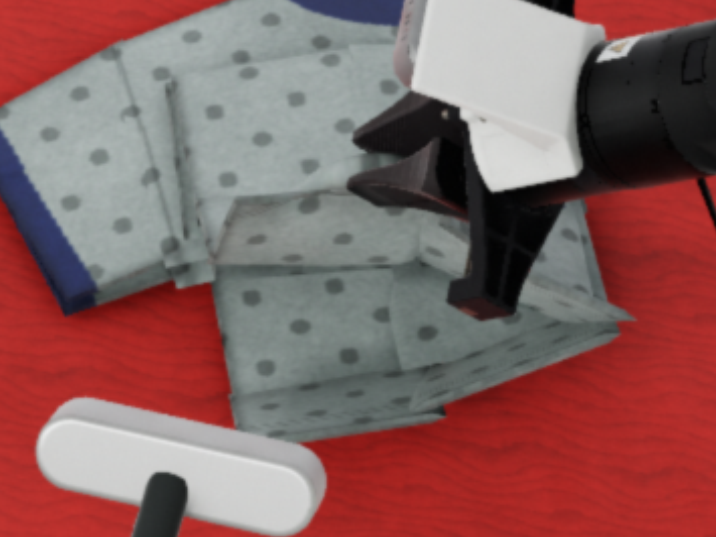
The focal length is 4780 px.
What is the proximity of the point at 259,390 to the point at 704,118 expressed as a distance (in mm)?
332

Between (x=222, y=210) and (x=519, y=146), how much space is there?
0.818 ft

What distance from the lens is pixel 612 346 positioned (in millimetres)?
2044

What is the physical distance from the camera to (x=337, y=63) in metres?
2.08

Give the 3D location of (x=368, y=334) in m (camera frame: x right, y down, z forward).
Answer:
(0.004, 0.028, 2.031)

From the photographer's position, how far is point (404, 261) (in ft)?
6.49

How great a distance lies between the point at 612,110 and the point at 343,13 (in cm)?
35.5

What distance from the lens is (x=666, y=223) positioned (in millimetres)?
2078

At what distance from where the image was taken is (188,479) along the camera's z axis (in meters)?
1.49

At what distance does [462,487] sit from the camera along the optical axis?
2004 millimetres

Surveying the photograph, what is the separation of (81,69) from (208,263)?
0.16m

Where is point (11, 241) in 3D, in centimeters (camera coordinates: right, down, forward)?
(-14.9, -1.2, 205.5)

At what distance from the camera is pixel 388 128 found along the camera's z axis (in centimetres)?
188.9

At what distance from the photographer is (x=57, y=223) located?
2.05m

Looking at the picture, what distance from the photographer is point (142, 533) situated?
4.836 feet

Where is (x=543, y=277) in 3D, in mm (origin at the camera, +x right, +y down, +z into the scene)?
(75, 4, 1938)

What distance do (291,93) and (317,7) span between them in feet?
0.21
